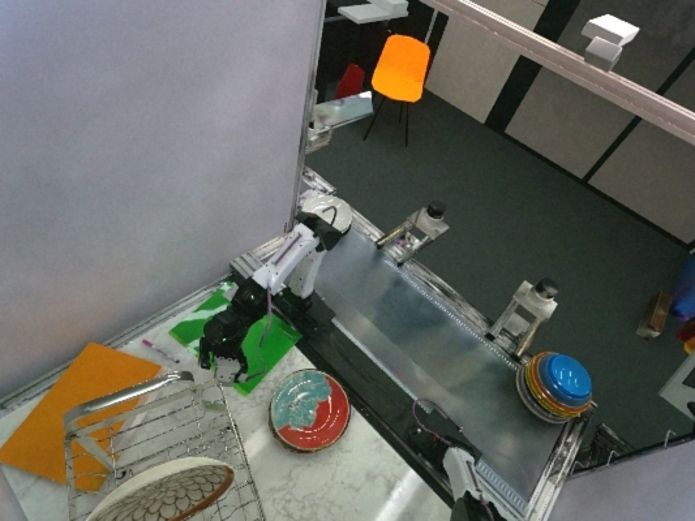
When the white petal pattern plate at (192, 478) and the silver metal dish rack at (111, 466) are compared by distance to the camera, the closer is the white petal pattern plate.
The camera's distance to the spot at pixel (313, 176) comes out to 1.755 m.
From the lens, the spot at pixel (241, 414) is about 1.046 m away.
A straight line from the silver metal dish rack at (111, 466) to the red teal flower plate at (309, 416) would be 0.463 m long.
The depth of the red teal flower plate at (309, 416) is 1.051 m.
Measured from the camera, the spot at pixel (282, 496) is 0.944 m away.
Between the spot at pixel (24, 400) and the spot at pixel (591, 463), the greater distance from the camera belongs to the spot at pixel (591, 463).
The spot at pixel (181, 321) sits 1.179 m from the camera.
